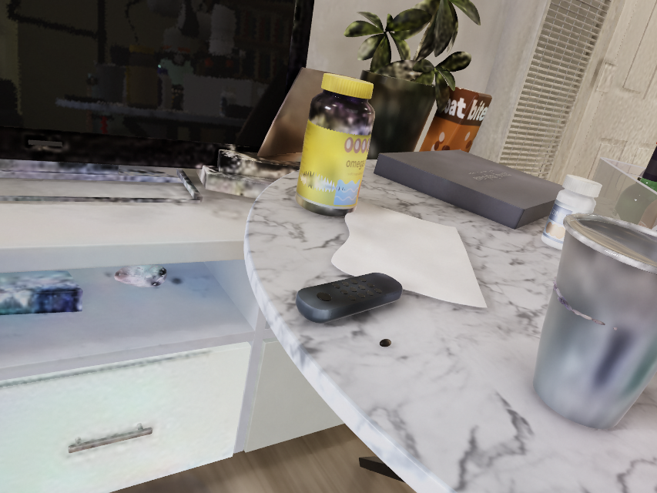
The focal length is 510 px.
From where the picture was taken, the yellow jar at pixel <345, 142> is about 579mm away.
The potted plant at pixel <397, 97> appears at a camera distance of 1094mm.
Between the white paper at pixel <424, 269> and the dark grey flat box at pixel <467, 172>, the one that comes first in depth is the white paper.
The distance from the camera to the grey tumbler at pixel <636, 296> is 285mm.
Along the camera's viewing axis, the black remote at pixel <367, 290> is 423mm out.
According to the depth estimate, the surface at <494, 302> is 487mm from the camera.
